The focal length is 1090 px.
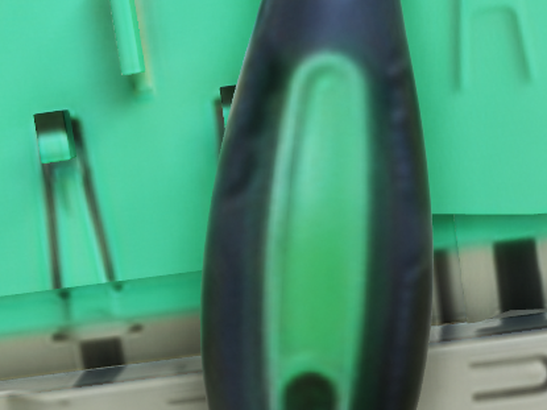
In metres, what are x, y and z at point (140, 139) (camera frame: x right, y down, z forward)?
(-0.021, -0.010, 0.172)

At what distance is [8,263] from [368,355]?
65mm

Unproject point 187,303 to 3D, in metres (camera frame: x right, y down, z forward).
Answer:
(-0.014, 0.016, 0.179)

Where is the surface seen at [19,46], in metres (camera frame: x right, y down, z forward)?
(-0.040, -0.025, 0.171)

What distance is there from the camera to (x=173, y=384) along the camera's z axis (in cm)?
17.2

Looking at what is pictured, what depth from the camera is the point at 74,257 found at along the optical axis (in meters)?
0.176

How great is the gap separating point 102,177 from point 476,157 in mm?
59

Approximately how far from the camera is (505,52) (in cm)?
16.7

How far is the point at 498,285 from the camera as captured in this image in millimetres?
176

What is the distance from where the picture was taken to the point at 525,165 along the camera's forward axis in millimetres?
169

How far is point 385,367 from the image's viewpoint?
0.478 feet

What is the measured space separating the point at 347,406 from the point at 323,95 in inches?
1.63

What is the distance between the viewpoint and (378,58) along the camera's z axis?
147mm

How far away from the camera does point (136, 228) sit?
174 millimetres

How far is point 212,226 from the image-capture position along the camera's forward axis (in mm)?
152
